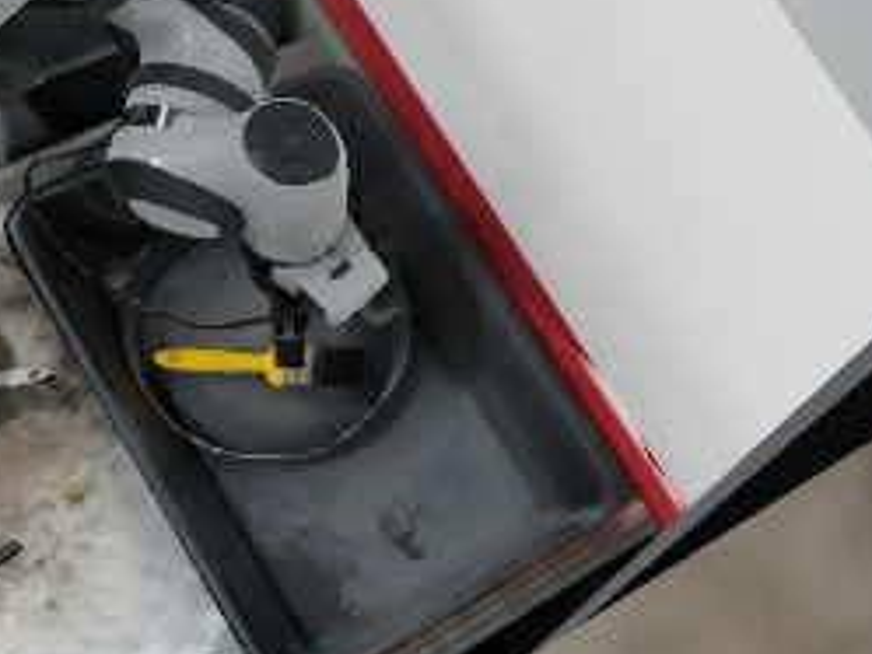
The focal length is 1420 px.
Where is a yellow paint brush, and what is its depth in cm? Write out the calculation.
Location: (337, 358)
Endpoints: (158, 367), (363, 367)
Span in the image = 363 - 158 = 205 px
Physical span: about 20.6 cm
Distance = focal length * physical span / span in the image = 1420 * 20.6 / 205 = 142.7 cm
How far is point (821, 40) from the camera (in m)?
0.809
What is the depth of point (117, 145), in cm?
106.3
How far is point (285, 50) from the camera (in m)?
1.611
